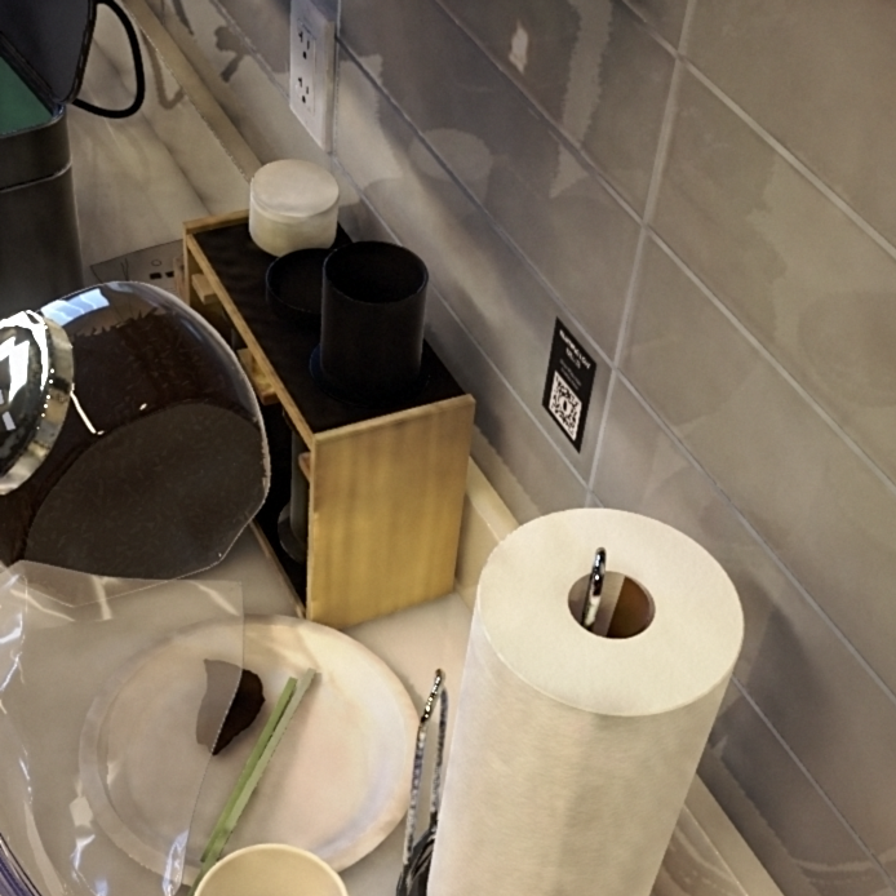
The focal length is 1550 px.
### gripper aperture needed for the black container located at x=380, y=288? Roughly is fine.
The black container located at x=380, y=288 measures 7 cm across.

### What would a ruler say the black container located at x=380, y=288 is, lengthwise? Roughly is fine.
From one end to the other, the black container located at x=380, y=288 is roughly 11 cm.

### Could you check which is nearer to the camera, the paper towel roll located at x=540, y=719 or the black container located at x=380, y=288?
Of the paper towel roll located at x=540, y=719 and the black container located at x=380, y=288, the one in front from the camera's view is the paper towel roll.

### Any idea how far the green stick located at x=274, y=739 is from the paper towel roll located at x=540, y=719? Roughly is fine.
In the real scene, the green stick located at x=274, y=739 and the paper towel roll located at x=540, y=719 are separated by 37 cm, point to point.

